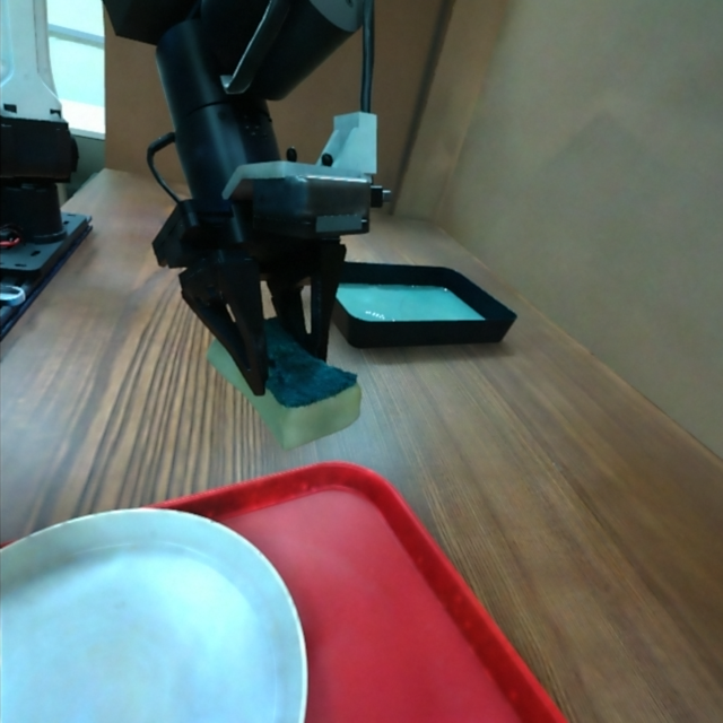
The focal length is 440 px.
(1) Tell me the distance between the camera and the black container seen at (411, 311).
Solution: 643mm
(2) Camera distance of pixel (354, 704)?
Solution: 224mm
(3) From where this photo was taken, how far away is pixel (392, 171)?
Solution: 1117mm
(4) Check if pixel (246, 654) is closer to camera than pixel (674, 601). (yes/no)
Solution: yes
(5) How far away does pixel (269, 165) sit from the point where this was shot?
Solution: 184mm
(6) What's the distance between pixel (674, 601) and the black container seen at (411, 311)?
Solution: 436mm
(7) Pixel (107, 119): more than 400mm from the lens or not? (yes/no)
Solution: yes
